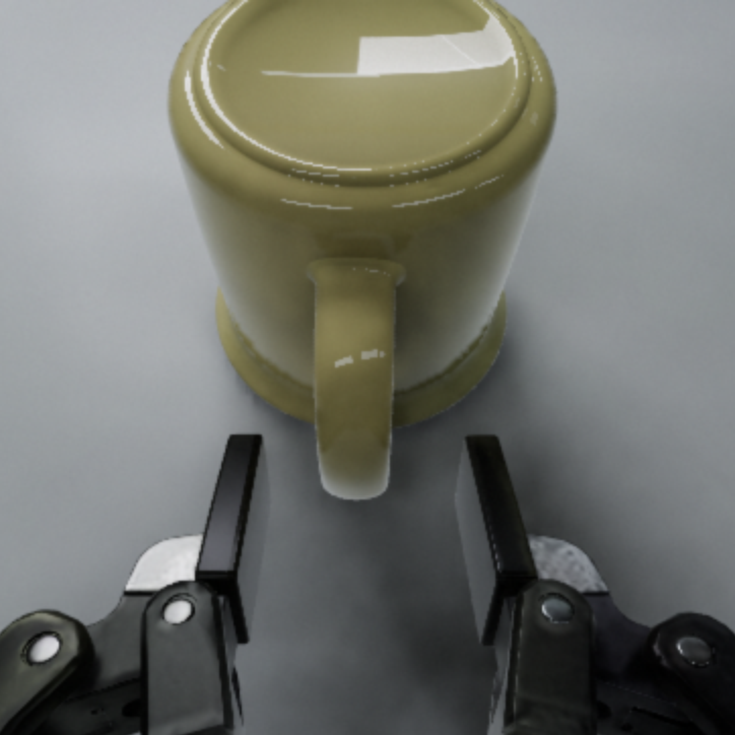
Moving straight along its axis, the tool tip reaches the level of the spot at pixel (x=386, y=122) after 3.2 centimeters.
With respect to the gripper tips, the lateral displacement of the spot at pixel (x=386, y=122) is 0.4 centimeters to the right.
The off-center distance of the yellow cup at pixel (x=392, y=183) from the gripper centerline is 0.5 centimeters to the right.
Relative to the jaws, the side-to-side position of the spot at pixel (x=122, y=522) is 6.8 centimeters to the left.
